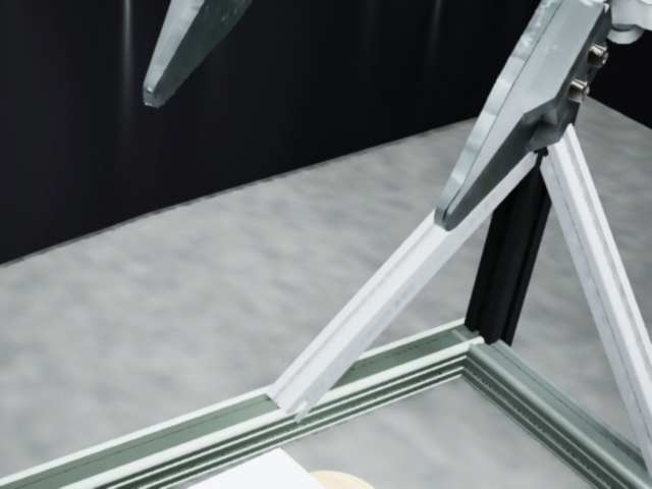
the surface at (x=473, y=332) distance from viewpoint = 6.0 ft
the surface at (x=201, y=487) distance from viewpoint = 2.0 ft
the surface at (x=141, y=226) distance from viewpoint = 6.6 ft
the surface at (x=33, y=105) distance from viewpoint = 5.9 ft
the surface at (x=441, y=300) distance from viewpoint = 6.5 ft
